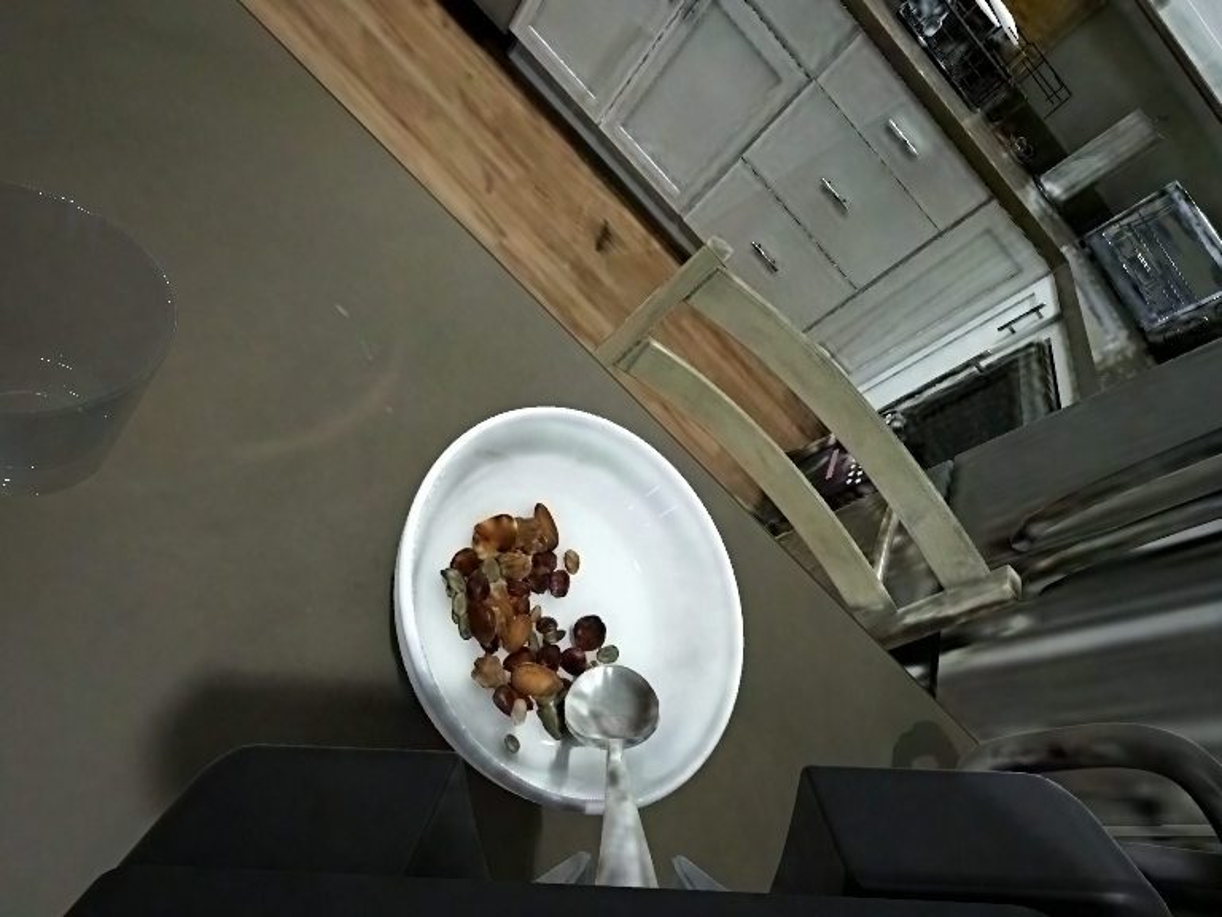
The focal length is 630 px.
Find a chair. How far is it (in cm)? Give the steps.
Location: (965, 593)
Edges: (654, 291), (969, 619)
Size in the image = √((969 − 654)² + (619 − 291)²) = 455 px
Real size ≈ 43.5 cm
Depth = focal length × real size ÷ size in the image = 630 × 43.5 ÷ 455 = 60.2 cm
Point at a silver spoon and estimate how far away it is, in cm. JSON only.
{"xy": [603, 691], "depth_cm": 27.8}
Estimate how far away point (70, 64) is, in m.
0.297
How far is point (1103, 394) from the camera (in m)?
1.083
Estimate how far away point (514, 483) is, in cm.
30.2
